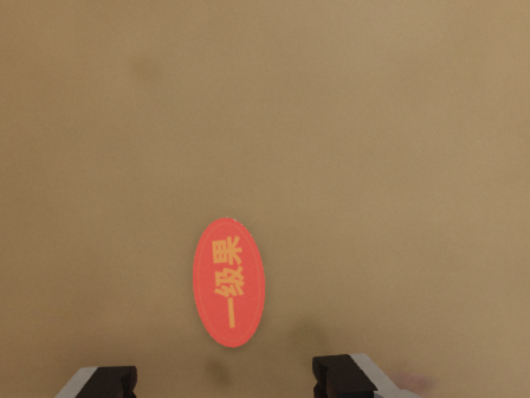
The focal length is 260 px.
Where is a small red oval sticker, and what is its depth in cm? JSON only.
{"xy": [225, 257], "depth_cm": 12.3}
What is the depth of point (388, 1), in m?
0.136
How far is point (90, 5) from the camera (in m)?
0.129
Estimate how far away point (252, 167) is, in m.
0.128
